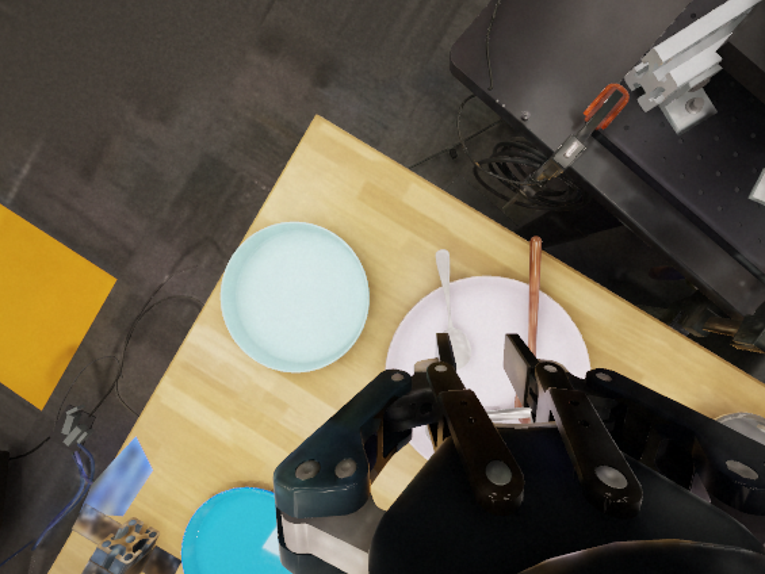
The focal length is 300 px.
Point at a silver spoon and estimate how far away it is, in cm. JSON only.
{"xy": [459, 351], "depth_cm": 37.4}
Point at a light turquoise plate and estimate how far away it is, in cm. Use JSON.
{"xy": [285, 295], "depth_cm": 38.4}
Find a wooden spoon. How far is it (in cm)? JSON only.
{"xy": [534, 274], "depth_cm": 34.1}
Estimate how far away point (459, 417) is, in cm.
8.7
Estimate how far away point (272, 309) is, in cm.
38.5
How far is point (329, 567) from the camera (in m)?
0.07
